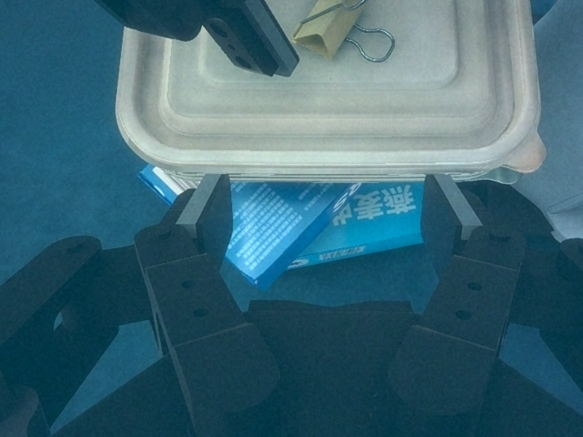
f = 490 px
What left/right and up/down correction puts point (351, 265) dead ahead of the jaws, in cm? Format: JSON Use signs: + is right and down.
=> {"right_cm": 2.1, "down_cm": 12.6}
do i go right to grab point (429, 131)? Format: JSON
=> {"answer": true}
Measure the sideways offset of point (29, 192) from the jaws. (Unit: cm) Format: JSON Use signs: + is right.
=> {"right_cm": -22.3}
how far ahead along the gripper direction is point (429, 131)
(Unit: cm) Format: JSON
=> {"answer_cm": 5.4}
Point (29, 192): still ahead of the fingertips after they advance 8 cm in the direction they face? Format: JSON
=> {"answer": true}
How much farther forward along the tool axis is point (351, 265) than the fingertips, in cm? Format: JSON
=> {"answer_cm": 15.8}
